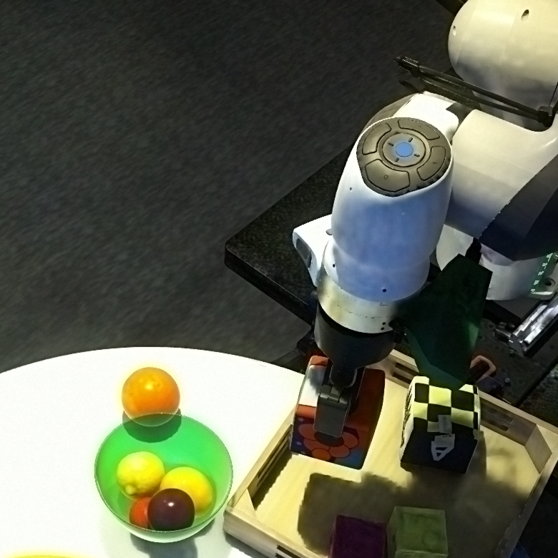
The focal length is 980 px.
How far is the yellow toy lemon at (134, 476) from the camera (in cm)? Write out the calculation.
Actual span ~ 5.6 cm
Endpoints: (116, 480), (164, 471)
Span in the image = sqrt((164 - 116)**2 + (480 - 471)**2) = 49 px
Depth = focal length * actual span / span in the image = 980 * 5.6 / 49 = 112.0 cm
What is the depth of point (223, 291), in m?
2.71
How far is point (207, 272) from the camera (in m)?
2.75
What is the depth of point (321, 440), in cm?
100.1
